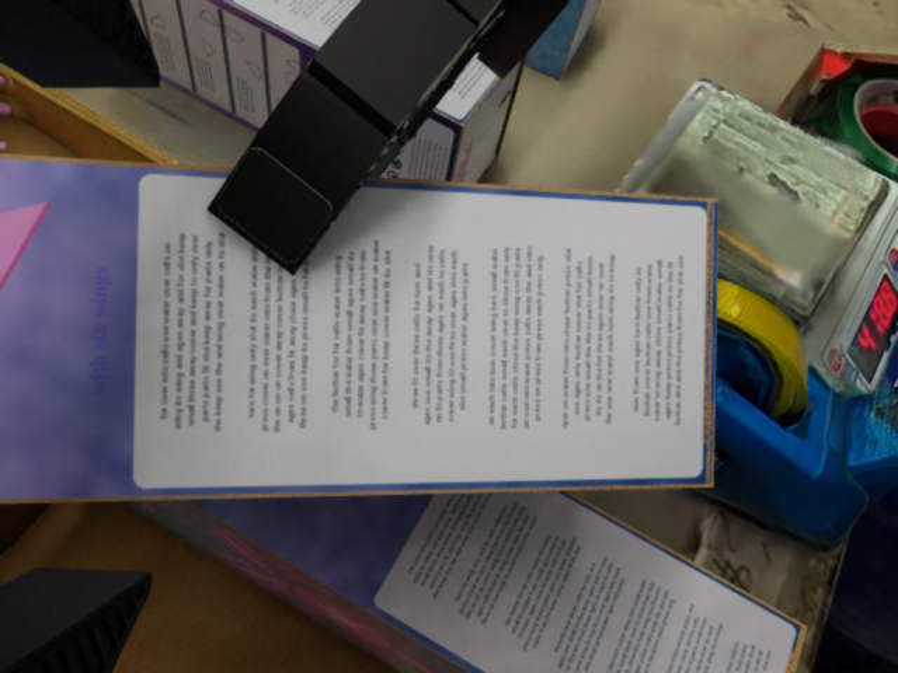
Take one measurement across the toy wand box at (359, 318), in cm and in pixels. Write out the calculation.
True span: about 8.2 cm
Edge pixels: (359, 187), (359, 495)
Span in pixels = 495 - 187 = 308 px
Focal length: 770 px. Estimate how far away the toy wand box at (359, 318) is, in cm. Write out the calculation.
Depth = focal length * true span / span in pixels = 770 * 8.2 / 308 = 20.5 cm
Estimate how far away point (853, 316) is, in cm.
46.9
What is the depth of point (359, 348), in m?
0.205
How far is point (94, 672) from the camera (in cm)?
15.0
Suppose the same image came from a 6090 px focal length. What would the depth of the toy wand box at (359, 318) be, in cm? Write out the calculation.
Depth = focal length * true span / span in pixels = 6090 * 8.2 / 308 = 162.1 cm
